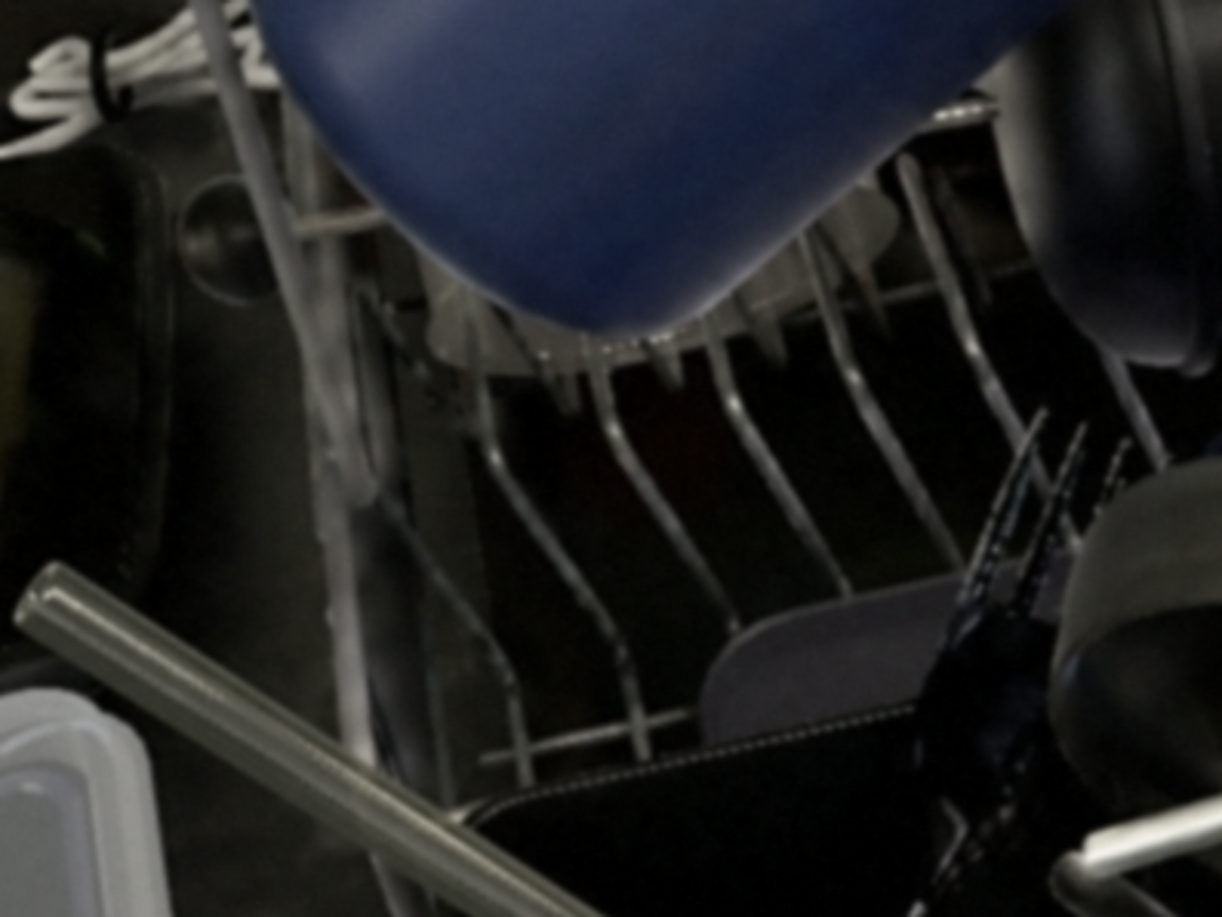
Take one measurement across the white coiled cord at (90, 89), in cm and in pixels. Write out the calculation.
Physical size ~ 2.7 cm
Endpoints: (72, 37), (102, 123)
Size in pixels = sqrt((102 - 72)**2 + (123 - 37)**2) = 91 px
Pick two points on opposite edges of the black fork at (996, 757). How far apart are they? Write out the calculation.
Physical size ~ 2.3 cm
Endpoints: (908, 722), (1055, 781)
Size in pixels = sqrt((1055 - 908)**2 + (781 - 722)**2) = 158 px
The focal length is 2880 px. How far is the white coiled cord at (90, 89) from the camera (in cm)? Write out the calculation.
Depth = focal length * physical size / size in pixels = 2880 * 2.7 / 91 = 85.5 cm
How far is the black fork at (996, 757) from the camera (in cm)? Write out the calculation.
Depth = focal length * physical size / size in pixels = 2880 * 2.3 / 158 = 41.9 cm
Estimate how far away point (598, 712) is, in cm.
62.6
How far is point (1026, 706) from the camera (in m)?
0.416
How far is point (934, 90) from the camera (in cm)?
37.2
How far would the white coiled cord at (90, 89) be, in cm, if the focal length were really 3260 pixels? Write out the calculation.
Depth = focal length * physical size / size in pixels = 3260 * 2.7 / 91 = 96.7 cm
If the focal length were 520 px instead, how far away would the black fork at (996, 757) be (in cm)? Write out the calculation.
Depth = focal length * physical size / size in pixels = 520 * 2.3 / 158 = 7.6 cm
